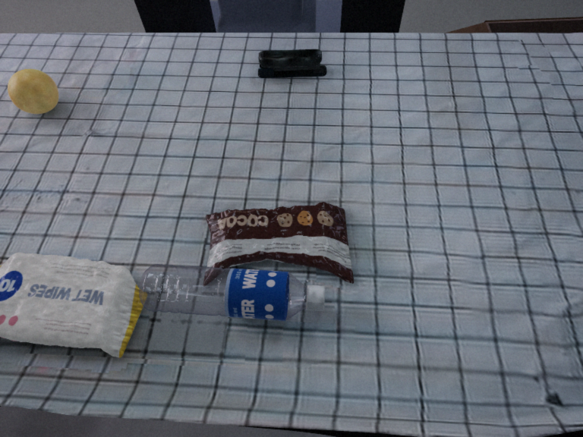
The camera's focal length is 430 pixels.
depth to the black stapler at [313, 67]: 76 centimetres
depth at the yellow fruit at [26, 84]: 69 centimetres
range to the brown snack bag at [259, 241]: 58 centimetres
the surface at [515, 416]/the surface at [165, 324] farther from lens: The surface at [165, 324]
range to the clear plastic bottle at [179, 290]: 51 centimetres
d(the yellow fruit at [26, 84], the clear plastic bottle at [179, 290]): 46 centimetres
